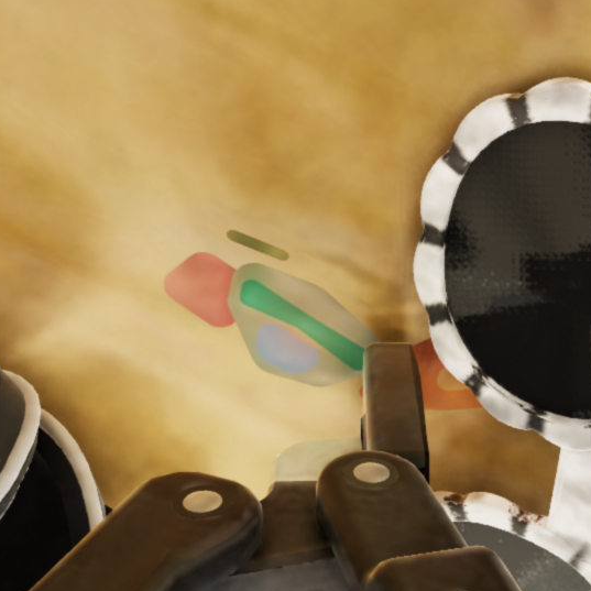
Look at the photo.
* **range to the surface at <153, 374> (cm):** 17.1
* **camera depth of the white sunglasses at <589, 288> (cm):** 14.0
* **farther object (the surface at <256, 406> | the surface at <548, 18>):** surface at <256, 406>
* **Distance (the white sunglasses at <589, 288>, the surface at <374, 152>) (cm):** 3.5
* **the surface at <234, 188> depth estimate (cm):** 15.5
